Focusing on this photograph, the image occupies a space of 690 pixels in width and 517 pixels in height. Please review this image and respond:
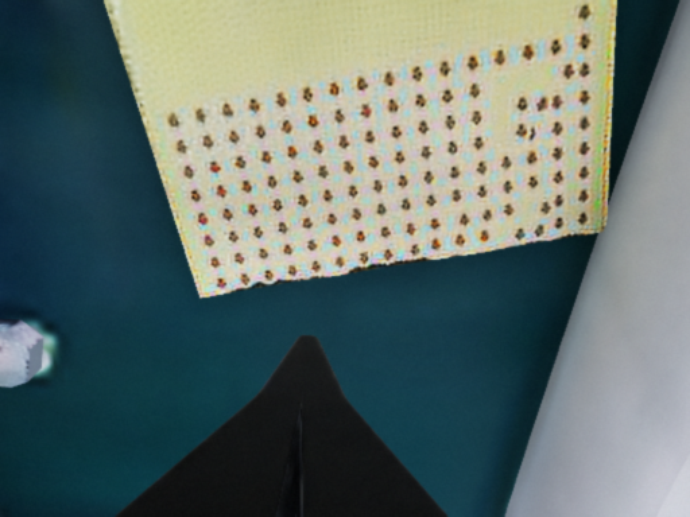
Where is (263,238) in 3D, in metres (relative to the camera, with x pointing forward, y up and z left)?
(0.151, 0.006, 0.026)

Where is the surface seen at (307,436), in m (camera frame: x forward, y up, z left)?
(0.065, -0.025, 0.005)

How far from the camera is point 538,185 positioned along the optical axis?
14.8cm

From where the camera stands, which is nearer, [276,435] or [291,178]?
[276,435]

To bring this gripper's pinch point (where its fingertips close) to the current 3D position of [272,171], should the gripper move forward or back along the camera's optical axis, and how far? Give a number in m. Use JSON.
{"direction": "forward", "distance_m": 0.028}

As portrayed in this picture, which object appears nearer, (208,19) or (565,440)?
(208,19)

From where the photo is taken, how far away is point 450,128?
141 mm

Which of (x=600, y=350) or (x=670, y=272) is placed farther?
(x=600, y=350)

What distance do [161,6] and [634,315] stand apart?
0.16m

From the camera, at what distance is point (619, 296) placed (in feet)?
0.47

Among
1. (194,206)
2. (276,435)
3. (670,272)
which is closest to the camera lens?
(276,435)

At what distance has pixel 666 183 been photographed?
12.9cm

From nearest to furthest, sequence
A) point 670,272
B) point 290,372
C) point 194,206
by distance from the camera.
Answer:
point 290,372 → point 670,272 → point 194,206

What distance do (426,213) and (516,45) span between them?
0.06m

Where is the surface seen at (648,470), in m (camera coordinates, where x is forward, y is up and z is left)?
(0.123, -0.056, -0.081)

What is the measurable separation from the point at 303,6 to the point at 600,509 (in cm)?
17.1

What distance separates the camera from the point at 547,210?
0.15 meters

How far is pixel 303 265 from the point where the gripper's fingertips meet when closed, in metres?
0.04

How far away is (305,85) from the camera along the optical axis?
135 millimetres

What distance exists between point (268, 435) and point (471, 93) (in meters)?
0.11

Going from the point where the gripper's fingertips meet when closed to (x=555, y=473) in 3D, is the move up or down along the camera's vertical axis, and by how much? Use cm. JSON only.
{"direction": "down", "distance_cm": 5.3}

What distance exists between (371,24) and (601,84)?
0.07 metres

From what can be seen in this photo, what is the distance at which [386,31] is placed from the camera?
131mm

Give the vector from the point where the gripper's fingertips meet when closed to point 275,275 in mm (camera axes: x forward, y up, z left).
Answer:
(40, 18, 14)

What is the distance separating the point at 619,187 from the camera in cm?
14.9

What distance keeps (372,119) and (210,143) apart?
0.161ft

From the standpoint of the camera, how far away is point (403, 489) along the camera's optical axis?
0.06m
